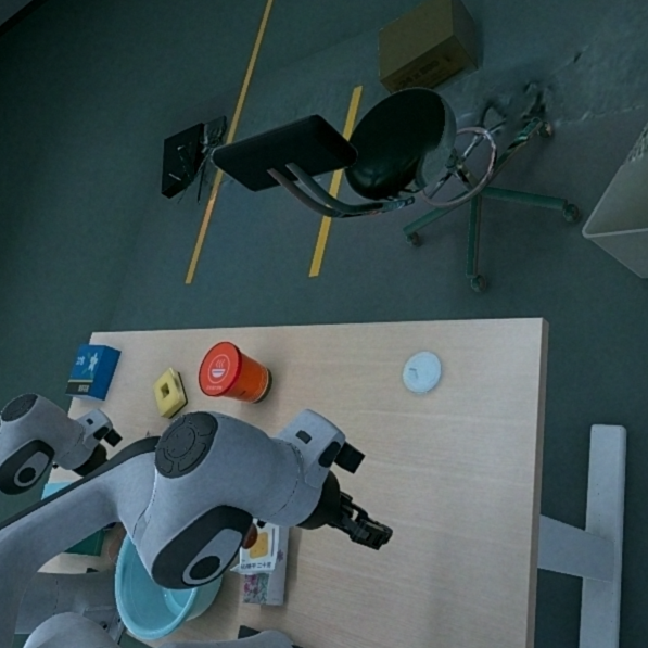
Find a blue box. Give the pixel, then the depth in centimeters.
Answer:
(96, 363), 164.4 centimeters

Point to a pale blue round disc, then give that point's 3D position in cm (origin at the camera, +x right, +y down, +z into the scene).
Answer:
[424,366], at (16.9, 7.1, 107.3)

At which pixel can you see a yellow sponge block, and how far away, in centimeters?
[172,399], 143.0 centimeters

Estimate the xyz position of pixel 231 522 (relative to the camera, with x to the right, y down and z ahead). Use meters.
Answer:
(-0.090, 0.193, 0.623)

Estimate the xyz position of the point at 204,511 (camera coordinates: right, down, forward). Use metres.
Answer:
(-0.114, 0.180, 0.613)

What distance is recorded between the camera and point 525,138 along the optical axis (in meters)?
1.873

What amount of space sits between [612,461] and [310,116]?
40.47 inches

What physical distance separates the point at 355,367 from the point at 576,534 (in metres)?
0.544

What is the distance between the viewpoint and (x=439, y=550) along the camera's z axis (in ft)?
3.108

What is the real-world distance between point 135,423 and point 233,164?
0.667 metres

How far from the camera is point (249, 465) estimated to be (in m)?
0.620

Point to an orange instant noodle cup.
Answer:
(258, 376)

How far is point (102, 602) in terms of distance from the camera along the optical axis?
128.7cm

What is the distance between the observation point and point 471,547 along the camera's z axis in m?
0.919

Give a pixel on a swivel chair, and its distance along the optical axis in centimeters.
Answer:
(415, 139), 151.1 centimeters

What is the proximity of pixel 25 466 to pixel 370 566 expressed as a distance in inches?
25.61

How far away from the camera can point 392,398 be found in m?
1.094

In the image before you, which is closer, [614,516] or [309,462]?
[309,462]

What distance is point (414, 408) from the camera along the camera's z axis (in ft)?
3.479

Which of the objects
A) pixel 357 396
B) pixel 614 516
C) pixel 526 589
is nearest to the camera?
pixel 526 589

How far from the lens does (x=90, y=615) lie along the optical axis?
1269 millimetres

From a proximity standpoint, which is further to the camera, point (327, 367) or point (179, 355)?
point (179, 355)
